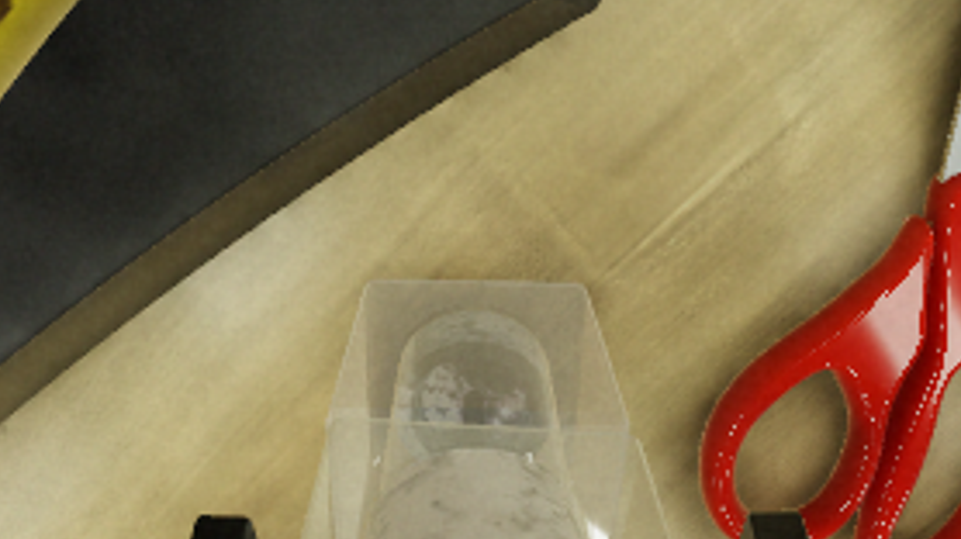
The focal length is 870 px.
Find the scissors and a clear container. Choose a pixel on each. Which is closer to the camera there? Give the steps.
Scissors: pixel (948, 264), depth ≈ 14.2 cm
Clear container: pixel (502, 367), depth ≈ 12.1 cm
Compare the depths: 12.1 < 14.2
Closer: clear container
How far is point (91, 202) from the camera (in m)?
0.117
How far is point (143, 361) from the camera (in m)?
0.159
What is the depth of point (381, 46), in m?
0.116
